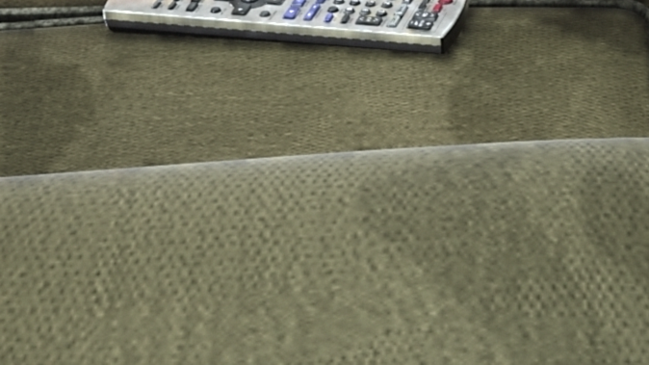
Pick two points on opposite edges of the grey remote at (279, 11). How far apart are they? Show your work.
Physical size: about 19.5 cm
Edges: (107, 0), (463, 24)
Size in the image = sqrt((463 - 107)^2 + (24 - 0)^2) = 357 px
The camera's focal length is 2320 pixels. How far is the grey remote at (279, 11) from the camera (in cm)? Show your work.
Distance from the camera = focal length * physical size / size in the image = 2320 * 19.5 / 357 = 126.7 cm
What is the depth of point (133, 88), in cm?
118.6
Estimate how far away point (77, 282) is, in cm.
61.8
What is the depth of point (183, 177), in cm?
65.9
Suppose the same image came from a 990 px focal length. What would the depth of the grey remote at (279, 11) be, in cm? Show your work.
Distance from the camera = focal length * physical size / size in the image = 990 * 19.5 / 357 = 54.1 cm
